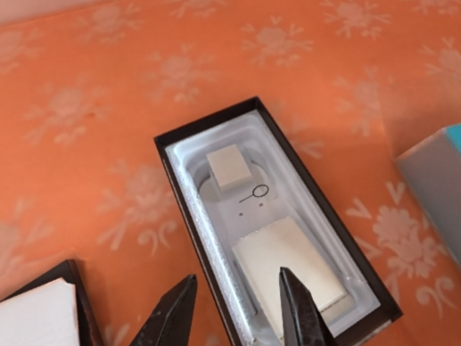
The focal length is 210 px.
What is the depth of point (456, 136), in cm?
16.2
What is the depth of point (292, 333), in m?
0.062
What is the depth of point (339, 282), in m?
0.140
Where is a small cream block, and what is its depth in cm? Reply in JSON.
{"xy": [239, 174], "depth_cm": 16.9}
